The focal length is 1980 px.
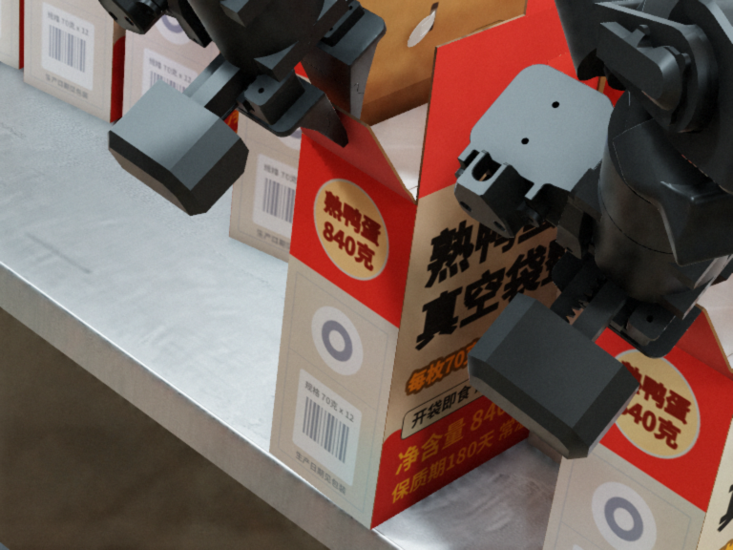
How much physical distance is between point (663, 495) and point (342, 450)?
22.0cm

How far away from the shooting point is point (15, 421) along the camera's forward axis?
2393 mm

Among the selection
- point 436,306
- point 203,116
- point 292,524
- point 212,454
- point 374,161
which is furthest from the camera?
point 292,524

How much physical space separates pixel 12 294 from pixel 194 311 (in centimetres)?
12.3

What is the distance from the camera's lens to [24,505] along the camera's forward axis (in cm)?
226.9

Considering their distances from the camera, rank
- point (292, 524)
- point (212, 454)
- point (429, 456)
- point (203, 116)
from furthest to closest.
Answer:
1. point (292, 524)
2. point (212, 454)
3. point (429, 456)
4. point (203, 116)

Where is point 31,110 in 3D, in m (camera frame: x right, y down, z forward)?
(-0.246, -0.121, 1.452)

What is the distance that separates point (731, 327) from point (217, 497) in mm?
1430

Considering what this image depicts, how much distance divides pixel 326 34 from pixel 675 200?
285mm

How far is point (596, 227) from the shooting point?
2.548 feet

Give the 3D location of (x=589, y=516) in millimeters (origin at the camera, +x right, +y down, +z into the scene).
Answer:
(112, 122, 997)

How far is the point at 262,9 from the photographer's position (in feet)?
2.836

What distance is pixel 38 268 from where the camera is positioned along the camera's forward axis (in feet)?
4.229

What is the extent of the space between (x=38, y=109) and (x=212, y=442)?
373 mm

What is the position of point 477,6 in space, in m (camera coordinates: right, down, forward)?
(0.061, -0.148, 1.090)

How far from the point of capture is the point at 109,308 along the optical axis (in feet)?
4.138

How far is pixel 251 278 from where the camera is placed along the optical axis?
1.306m

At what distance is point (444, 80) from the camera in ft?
3.139

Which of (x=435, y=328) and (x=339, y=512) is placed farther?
(x=339, y=512)

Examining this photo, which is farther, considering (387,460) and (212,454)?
(212,454)

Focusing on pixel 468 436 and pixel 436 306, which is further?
pixel 468 436

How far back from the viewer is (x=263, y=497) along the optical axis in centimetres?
117.8

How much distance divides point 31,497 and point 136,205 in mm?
996
